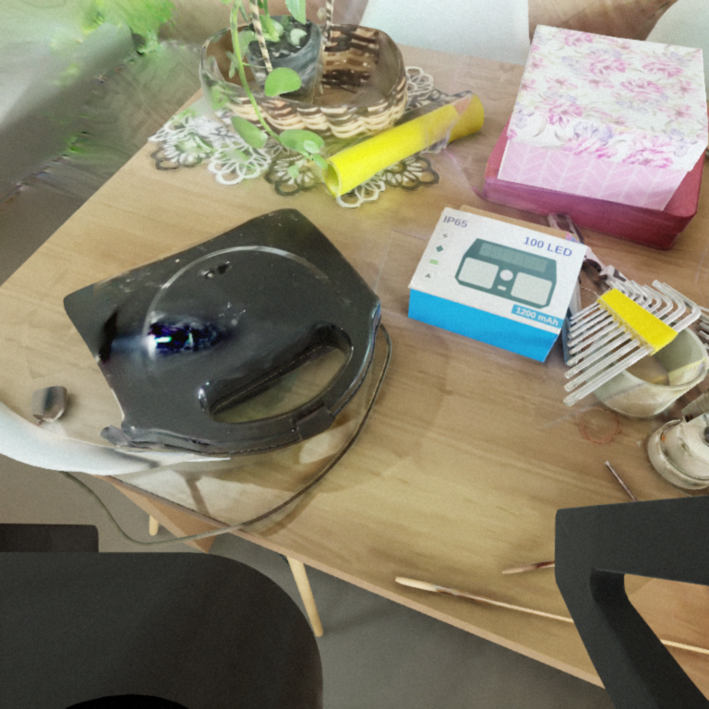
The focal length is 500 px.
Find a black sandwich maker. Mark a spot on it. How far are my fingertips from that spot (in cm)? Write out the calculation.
Where the fingertips would meet: at (327, 552), depth ≈ 9.9 cm
Black sandwich maker: at (231, 292), depth ≈ 43.3 cm
Forward = object depth - fingertip depth = 43.3 - 9.9 = 33.4 cm
Right of the fingertips ≈ -10.1 cm
Down from the fingertips ≈ -9.2 cm
Distance = √(forward² + right² + down²) = √(33.4² + (-10.1)² + (-9.2)²) = 36.1 cm
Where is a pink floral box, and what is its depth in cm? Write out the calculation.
Location: (570, 167)
Edges: (503, 157), (674, 191)
Size in pixels = √((674 - 503)² + (191 - 157)²) = 174 px
Actual size ≈ 17.5 cm
Depth = focal length · actual size / size in pixels = 500 · 17.5 / 174 = 50.3 cm
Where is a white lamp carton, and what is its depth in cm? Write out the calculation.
Location: (506, 270)
Edges: (423, 253), (569, 301)
Size in pixels = √((569 - 423)² + (301 - 253)²) = 154 px
Actual size ≈ 13.8 cm
Depth = focal length · actual size / size in pixels = 500 · 13.8 / 154 = 44.8 cm
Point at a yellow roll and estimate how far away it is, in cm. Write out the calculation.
Location: (454, 117)
Edges: (393, 122), (410, 157)
Size in pixels = √((410 - 393)² + (157 - 122)²) = 39 px
Actual size ≈ 4.7 cm
Depth = focal length · actual size / size in pixels = 500 · 4.7 / 39 = 60.3 cm
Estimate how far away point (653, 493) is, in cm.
41.9
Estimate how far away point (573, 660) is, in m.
0.35
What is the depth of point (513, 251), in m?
0.47
